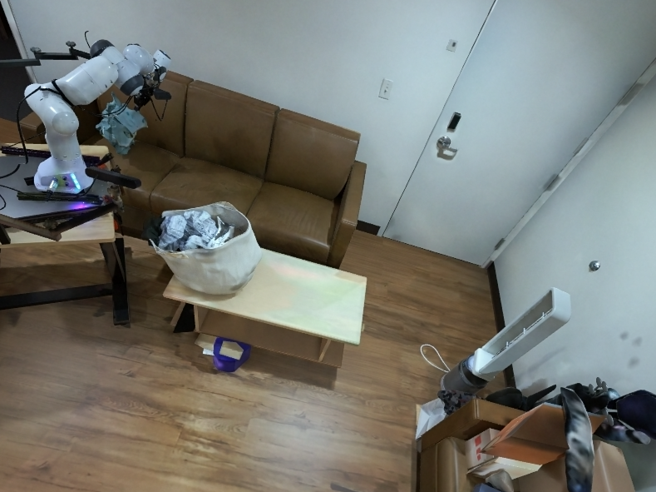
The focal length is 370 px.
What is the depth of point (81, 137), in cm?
242.9
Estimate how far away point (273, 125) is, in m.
2.493
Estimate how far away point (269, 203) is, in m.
2.472
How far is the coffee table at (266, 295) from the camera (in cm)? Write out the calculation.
Real size ≈ 57.7 cm
Opposite edges: (254, 346), (277, 253)
Apparent size = √((277 - 254)² + (346 - 253)²) = 96 px
Distance = focal length · real size / apparent size = 370 · 57.7 / 96 = 222.4 cm
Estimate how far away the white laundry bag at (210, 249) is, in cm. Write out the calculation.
Real size ≈ 44.0 cm
Opposite edges: (163, 258), (256, 242)
Apparent size = √((256 - 163)² + (258 - 242)²) = 94 px
Distance = focal length · real size / apparent size = 370 · 44.0 / 94 = 173.2 cm
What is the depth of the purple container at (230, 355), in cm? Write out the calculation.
Real size ≈ 26.8 cm
Opposite edges: (203, 350), (247, 359)
Apparent size = √((247 - 203)² + (359 - 350)²) = 45 px
Distance = focal length · real size / apparent size = 370 · 26.8 / 45 = 220.4 cm
